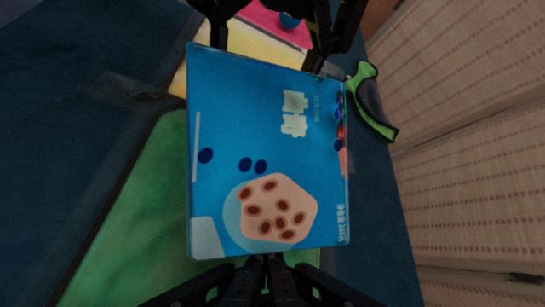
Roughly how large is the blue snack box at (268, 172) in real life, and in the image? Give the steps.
True size ≈ 15.6 cm
Edges: (268, 62), (268, 254)
Size in pixels = 254 − 62 = 192 px
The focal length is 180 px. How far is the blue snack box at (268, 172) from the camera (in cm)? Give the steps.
Depth = focal length × true size / size in pixels = 180 × 15.6 / 192 = 14.6 cm
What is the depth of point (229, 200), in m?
0.131
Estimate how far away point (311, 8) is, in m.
0.151
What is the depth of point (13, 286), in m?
0.154
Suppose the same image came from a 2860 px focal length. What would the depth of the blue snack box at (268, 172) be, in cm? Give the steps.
Depth = focal length × true size / size in pixels = 2860 × 15.6 / 192 = 232.4 cm
